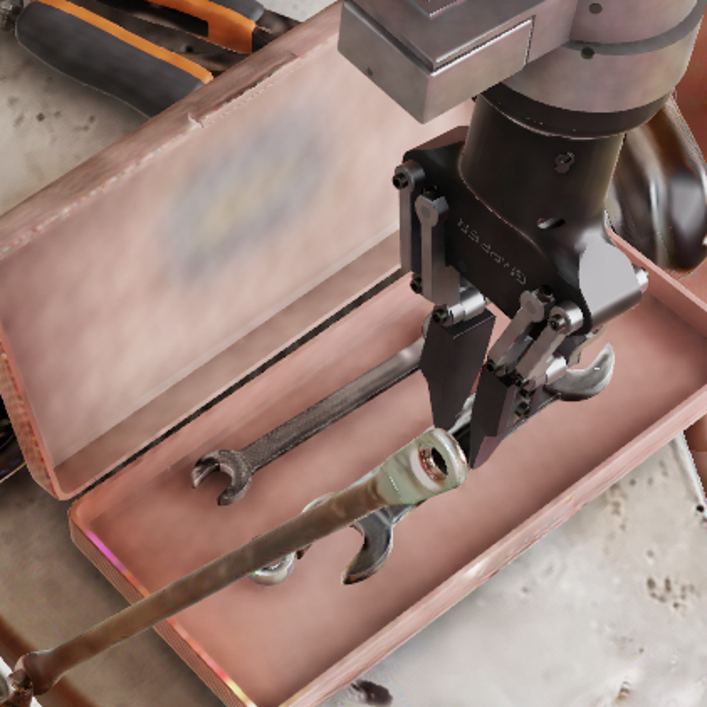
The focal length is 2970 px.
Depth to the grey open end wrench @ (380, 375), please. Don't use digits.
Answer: one hundred thirteen centimetres
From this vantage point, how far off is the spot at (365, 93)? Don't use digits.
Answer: one hundred eleven centimetres
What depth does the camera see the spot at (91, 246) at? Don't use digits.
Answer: one hundred six centimetres
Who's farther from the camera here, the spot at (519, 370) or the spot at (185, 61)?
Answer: the spot at (185, 61)
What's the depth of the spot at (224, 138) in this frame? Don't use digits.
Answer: one hundred seven centimetres
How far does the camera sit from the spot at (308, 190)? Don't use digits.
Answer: one hundred eleven centimetres
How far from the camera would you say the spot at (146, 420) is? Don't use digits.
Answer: one hundred ten centimetres
